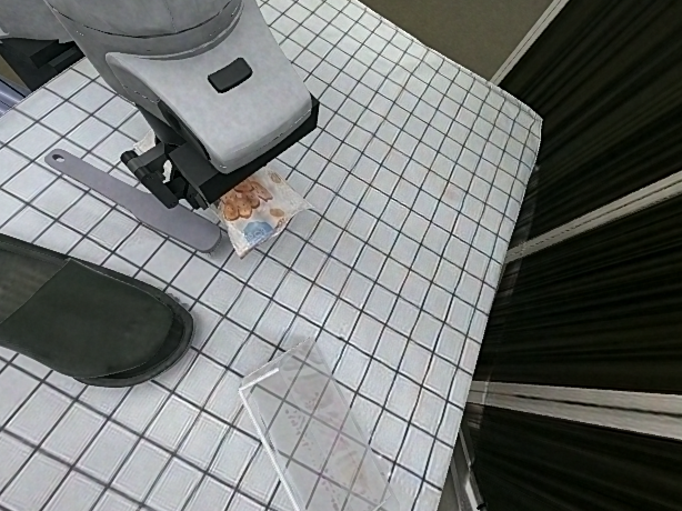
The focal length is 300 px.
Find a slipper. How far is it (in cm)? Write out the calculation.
Location: (69, 301)
Edges: (30, 358), (68, 255)
Size in pixels = √((68 − 30)² + (358 − 255)²) = 110 px
True size ≈ 10.8 cm
Depth = focal length × true size ÷ size in pixels = 300 × 10.8 ÷ 110 = 29.5 cm
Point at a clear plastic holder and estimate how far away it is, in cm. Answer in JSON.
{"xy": [311, 412], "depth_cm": 27.1}
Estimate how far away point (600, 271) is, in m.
0.758
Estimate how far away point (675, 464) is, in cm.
47.1
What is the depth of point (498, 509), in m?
0.851
